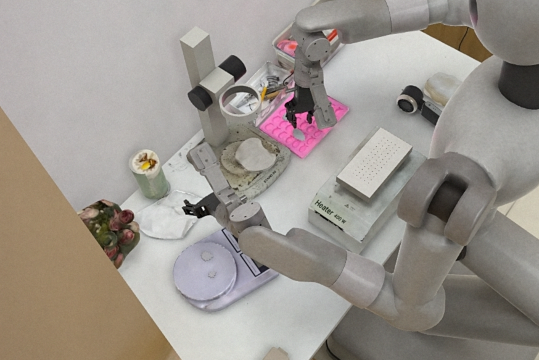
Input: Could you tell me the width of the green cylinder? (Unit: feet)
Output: Around 0.2 feet.
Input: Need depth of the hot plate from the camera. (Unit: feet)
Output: Around 4.3 feet.
